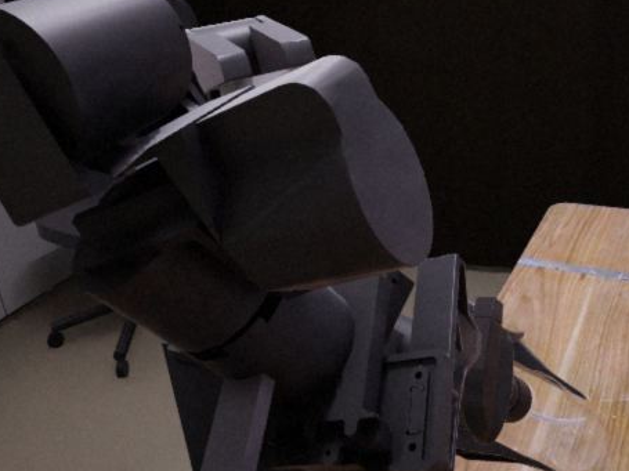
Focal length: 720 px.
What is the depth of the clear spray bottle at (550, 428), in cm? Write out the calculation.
Actual size ≈ 5.6 cm
Endpoints: (535, 459), (569, 391)
Size in pixels = √((569 - 535)² + (459 - 391)²) = 76 px
Depth = focal length × actual size / size in pixels = 720 × 5.6 / 76 = 53.1 cm
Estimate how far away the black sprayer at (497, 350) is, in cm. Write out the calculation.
Actual size ≈ 8.7 cm
Endpoints: (497, 299), (497, 434)
Size in pixels = 434 - 299 = 135 px
Depth = focal length × actual size / size in pixels = 720 × 8.7 / 135 = 46.4 cm
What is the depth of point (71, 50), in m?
0.212
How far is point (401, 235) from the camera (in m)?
0.219
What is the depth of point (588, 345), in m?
0.823
